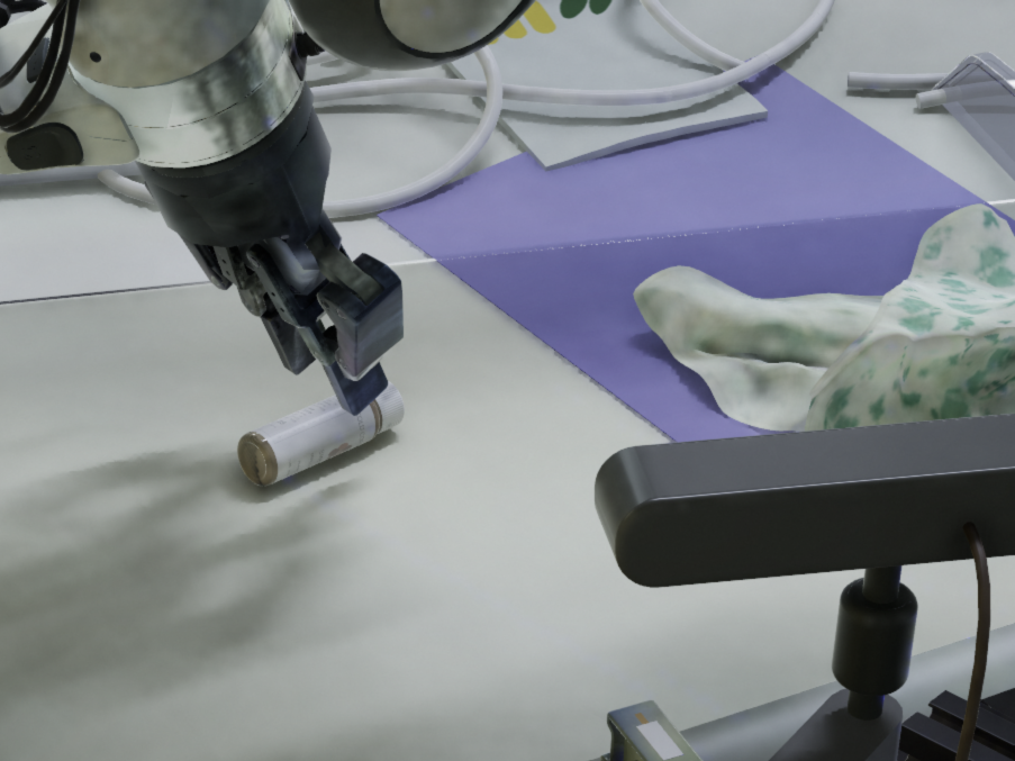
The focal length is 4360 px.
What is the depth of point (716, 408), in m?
1.91
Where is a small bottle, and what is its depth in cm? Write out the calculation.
Position in the image: (307, 441)
Edges: (240, 466), (401, 397)
Apparent size = sqrt((401 - 240)^2 + (466 - 397)^2) = 175 px
True size: about 7.9 cm
Depth = focal length * true size / apparent size = 4360 * 7.9 / 175 = 196.8 cm
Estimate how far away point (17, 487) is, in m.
1.83
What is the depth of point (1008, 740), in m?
1.58
